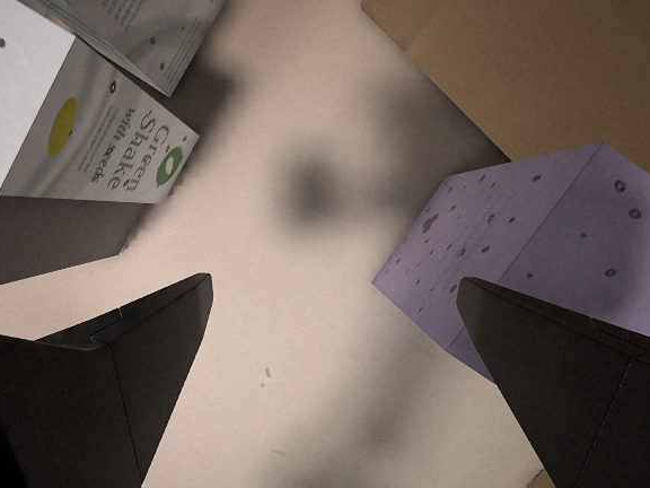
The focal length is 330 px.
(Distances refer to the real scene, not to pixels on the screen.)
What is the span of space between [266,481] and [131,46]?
370mm

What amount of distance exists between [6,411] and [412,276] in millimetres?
221

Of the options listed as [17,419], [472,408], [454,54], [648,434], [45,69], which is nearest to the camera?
[17,419]

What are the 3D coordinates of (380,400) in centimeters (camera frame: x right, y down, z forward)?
(4.7, 14.3, 31.3)

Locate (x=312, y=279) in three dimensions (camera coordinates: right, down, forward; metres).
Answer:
(-0.015, 0.032, 0.295)

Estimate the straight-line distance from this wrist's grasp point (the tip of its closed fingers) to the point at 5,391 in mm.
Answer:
86

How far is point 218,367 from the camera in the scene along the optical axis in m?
0.29

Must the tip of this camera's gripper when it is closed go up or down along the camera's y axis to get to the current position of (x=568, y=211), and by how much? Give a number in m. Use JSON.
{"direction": "up", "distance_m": 0.029}

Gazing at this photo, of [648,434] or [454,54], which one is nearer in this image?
[648,434]

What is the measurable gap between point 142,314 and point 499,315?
88mm

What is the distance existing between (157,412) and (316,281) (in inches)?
8.84

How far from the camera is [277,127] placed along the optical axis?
28.0 cm

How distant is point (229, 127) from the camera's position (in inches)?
10.84

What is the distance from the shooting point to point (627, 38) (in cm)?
16.4

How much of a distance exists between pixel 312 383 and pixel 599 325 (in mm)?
263

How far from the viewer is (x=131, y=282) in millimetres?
279

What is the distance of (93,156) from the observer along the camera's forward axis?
154 mm

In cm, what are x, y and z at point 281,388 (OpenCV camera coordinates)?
(-4.3, 13.2, 30.2)

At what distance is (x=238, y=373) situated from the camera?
0.30 metres

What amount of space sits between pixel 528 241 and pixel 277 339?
0.21m

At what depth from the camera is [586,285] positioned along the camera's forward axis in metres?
0.16

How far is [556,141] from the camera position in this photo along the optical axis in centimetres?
24.6

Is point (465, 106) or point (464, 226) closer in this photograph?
point (464, 226)

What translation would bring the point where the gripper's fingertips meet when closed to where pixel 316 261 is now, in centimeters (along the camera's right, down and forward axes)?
(-1.2, 0.0, 18.2)

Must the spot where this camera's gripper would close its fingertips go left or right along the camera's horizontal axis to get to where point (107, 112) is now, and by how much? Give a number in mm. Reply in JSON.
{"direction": "left", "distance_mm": 106}

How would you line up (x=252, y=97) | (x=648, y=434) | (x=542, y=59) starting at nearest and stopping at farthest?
(x=648, y=434), (x=542, y=59), (x=252, y=97)
